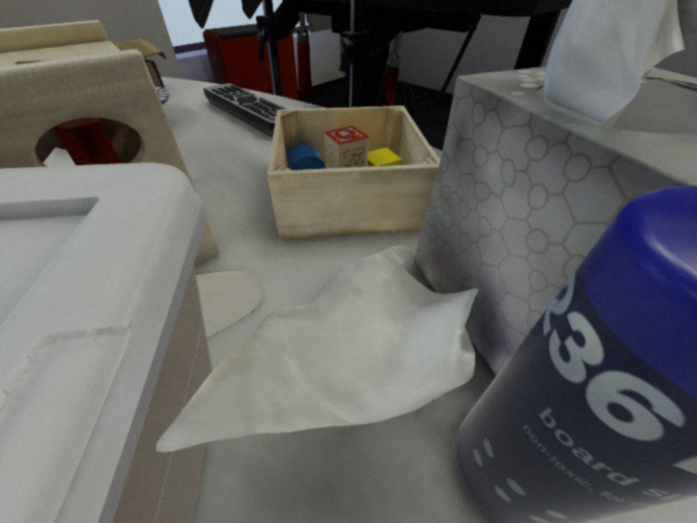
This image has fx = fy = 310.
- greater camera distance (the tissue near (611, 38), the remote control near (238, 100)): The remote control.
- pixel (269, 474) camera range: 15 centimetres.
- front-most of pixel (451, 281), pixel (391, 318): Pixel (391, 318).
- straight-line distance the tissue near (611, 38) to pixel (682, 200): 8 centimetres.
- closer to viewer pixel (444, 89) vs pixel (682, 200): Pixel (682, 200).
